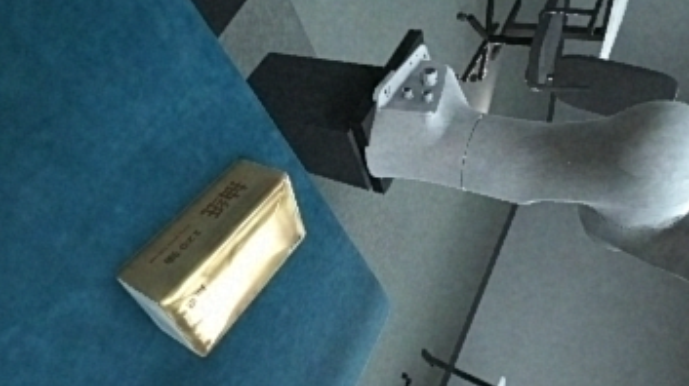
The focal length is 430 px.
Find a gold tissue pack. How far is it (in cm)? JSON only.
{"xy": [205, 262], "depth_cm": 34.3}
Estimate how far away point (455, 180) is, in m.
0.588
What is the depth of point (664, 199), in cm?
42.2
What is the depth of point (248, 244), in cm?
37.5
